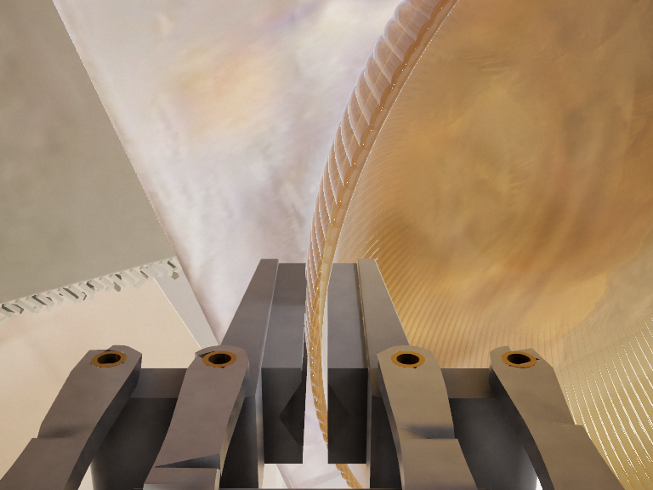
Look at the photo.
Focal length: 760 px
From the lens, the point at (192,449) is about 107 millimeters away.
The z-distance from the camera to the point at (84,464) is 108 millimeters.
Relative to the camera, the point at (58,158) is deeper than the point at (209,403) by 463 millimeters.
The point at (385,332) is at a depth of 154 millimeters.
